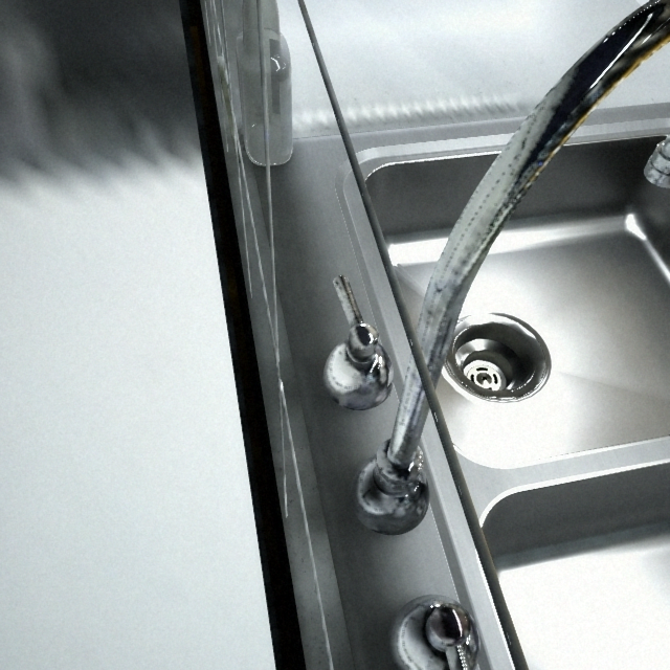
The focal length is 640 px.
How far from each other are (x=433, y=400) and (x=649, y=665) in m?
0.60

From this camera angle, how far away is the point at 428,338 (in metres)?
0.29

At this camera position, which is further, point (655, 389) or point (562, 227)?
point (562, 227)

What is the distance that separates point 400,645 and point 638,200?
2.148ft

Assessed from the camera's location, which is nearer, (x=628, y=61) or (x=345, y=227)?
(x=628, y=61)

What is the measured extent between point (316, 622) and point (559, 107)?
1.129 ft

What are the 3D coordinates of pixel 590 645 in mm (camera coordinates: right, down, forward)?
(214, 260, 539)

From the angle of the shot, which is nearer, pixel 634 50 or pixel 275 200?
pixel 634 50

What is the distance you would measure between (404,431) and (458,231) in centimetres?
15.1

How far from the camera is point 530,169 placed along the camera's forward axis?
237 millimetres

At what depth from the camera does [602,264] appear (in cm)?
79.0

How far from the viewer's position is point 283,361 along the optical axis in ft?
1.77

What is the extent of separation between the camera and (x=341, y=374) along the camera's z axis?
19.41 inches

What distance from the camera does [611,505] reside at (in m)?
0.55

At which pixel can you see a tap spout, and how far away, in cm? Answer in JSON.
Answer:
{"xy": [521, 164], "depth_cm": 23.6}

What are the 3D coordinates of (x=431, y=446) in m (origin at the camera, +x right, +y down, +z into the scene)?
(0.076, 0.087, 0.503)

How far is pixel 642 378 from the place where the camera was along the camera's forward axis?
0.70m

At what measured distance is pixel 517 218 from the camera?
797 mm
